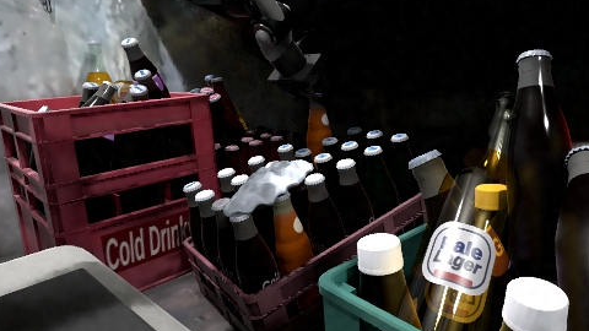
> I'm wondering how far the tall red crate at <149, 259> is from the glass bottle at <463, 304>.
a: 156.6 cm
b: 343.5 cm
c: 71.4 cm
c
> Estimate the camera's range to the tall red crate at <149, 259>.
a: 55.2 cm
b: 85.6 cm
b
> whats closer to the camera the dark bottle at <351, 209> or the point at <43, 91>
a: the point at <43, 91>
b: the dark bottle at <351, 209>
b
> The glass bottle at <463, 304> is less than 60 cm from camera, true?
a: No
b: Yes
b
